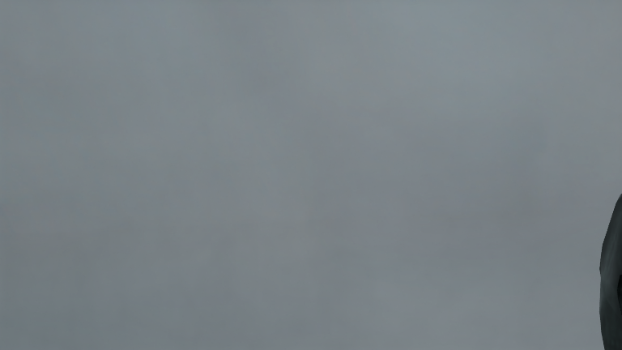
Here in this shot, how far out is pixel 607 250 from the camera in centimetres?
10.5

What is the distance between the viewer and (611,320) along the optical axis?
99 mm

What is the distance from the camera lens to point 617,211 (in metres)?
0.102

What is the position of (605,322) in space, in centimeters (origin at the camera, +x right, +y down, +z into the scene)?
(4.3, 2.2, 10.1)

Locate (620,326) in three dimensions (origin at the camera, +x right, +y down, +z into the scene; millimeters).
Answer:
(43, 21, 96)

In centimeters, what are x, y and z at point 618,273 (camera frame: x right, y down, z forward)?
(4.3, 1.4, 9.7)

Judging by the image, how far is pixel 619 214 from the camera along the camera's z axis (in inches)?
3.99

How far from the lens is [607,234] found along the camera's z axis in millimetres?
106

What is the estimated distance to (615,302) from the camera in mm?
98

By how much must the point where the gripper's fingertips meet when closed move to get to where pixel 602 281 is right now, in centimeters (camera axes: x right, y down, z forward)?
(4.9, 0.8, 0.2)

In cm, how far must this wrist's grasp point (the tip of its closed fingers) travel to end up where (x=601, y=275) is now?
5.0

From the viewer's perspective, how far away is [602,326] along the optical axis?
0.102 meters

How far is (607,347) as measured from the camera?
100 mm

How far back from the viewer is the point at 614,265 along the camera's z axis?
0.099 metres
